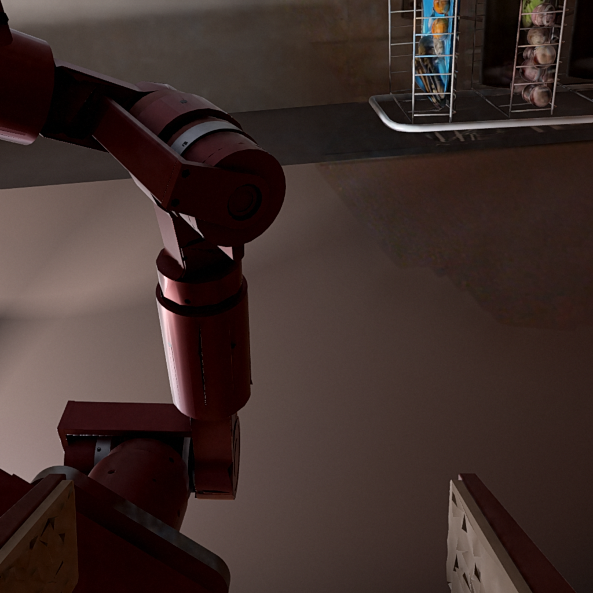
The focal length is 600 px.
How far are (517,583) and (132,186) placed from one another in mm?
1263

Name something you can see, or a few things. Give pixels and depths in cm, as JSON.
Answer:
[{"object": "onion", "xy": [537, 57], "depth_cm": 116.1}, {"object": "wire rack", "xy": [495, 47], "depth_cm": 137.8}]

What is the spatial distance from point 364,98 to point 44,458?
1369 millimetres

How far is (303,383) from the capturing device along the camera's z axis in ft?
4.83

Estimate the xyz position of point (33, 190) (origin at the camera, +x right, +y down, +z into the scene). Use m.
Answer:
(-0.553, -0.222, 1.261)

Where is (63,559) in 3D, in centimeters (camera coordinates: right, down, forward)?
(-4.5, 5.1, 11.5)

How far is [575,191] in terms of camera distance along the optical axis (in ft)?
4.20

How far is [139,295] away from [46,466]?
57.5cm

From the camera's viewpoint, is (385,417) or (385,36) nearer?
(385,417)

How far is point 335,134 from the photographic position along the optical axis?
1.47 m

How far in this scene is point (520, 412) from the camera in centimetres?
151.8

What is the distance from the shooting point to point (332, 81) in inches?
71.25

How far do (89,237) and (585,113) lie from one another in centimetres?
119.8

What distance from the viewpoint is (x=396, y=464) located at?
1.59 m

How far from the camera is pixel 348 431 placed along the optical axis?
1.53 metres

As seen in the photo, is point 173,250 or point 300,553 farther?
point 300,553

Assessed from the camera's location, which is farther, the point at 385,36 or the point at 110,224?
the point at 385,36

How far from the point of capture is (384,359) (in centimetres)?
144.7
